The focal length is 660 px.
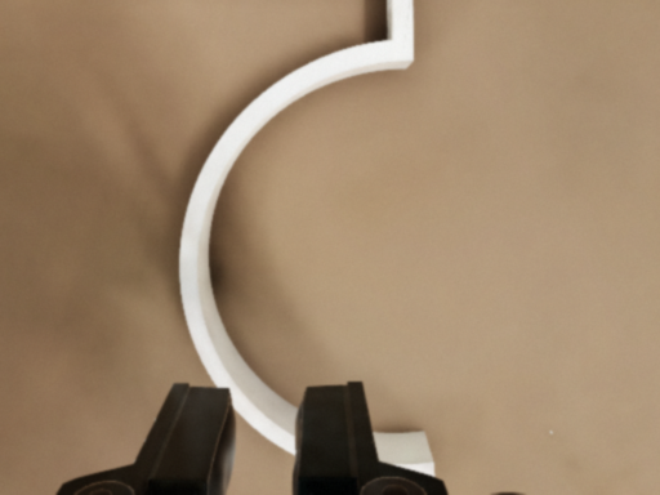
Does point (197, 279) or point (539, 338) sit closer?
point (197, 279)

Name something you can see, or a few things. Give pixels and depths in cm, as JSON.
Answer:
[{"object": "large white pipe clamp", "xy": [271, 413], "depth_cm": 25.6}]

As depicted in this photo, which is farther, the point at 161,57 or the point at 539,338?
the point at 539,338

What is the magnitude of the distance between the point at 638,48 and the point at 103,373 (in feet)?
0.812

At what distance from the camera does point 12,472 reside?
281mm

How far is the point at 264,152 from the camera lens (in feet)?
0.839

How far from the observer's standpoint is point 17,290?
26.5 cm

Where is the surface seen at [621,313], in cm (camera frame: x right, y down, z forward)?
(12.0, 2.7, 27.1)

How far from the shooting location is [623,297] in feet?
0.883

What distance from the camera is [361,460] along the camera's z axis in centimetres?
13.4

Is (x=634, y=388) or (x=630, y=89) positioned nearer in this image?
(x=630, y=89)

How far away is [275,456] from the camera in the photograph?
282 millimetres

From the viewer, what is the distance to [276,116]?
25.3 cm

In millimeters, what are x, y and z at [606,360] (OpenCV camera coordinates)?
(115, 47, 275)

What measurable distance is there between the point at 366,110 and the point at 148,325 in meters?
0.123

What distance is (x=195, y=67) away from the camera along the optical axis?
0.249 metres

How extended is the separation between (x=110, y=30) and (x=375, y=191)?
0.384 ft

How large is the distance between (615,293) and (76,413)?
0.750ft
